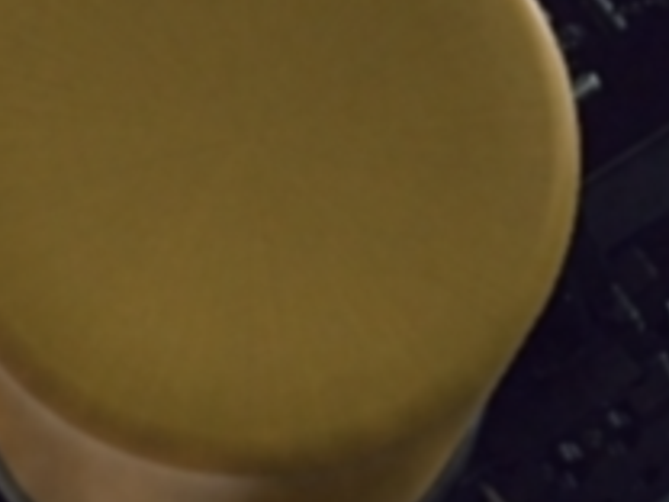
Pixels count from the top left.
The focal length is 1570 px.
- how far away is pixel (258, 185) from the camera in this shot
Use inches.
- 5.4 in
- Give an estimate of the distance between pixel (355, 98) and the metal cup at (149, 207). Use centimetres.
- 2.1 cm
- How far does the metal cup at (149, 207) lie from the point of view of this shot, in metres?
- 0.137 m
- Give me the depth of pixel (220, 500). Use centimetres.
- 14.8 cm
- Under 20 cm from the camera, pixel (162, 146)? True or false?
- true
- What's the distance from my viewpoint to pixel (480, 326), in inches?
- 5.4 in
